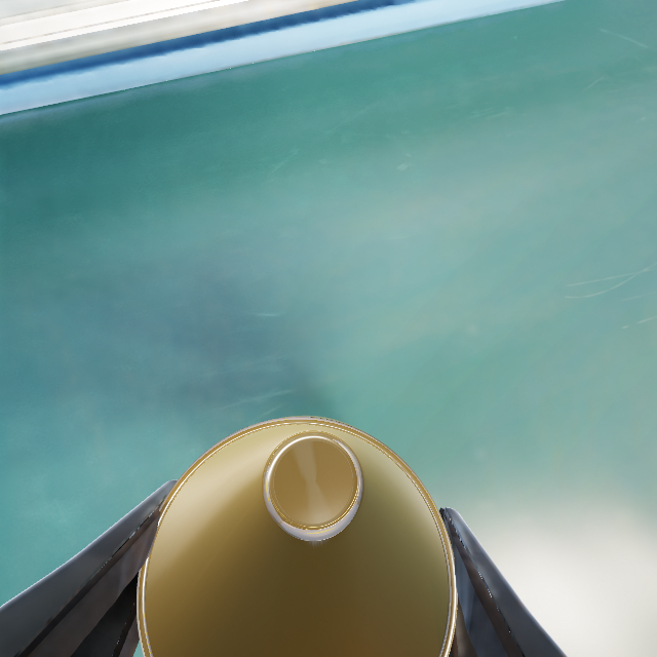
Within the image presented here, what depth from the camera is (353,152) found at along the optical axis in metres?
0.212

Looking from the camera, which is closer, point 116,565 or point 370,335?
point 116,565

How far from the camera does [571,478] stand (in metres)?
0.179

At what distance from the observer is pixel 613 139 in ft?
0.715

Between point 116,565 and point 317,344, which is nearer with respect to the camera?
point 116,565

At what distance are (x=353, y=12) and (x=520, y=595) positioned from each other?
357 millimetres

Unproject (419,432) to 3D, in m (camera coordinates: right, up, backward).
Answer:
(0.050, -0.058, -0.181)

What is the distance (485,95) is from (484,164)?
0.053m

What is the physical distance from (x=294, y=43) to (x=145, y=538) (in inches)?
11.36

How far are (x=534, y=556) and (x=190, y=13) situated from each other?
0.308 metres

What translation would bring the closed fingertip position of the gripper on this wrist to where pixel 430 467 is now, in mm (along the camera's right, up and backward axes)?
(62, -22, -83)

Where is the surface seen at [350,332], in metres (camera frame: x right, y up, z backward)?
(0.013, -0.002, -0.191)

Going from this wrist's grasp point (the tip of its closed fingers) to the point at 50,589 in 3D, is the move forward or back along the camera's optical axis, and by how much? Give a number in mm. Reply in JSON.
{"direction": "back", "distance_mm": 39}

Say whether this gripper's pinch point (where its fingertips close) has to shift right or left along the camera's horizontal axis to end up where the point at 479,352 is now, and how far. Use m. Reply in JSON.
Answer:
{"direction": "right", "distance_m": 0.094}

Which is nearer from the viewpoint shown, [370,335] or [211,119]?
[370,335]

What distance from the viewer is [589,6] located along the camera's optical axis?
238mm

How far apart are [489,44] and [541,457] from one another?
0.903 ft

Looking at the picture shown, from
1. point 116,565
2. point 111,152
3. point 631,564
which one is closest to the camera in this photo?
point 116,565

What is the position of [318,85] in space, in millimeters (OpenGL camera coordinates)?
(-7, 164, -221)

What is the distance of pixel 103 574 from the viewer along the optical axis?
6.1 cm

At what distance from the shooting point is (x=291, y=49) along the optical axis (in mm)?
230

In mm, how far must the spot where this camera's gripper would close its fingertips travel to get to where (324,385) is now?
92

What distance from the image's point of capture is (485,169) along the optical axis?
0.695ft

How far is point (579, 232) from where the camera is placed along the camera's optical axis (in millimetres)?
205

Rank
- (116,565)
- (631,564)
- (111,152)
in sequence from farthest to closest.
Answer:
1. (111,152)
2. (631,564)
3. (116,565)

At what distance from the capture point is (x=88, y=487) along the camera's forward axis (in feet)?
0.568
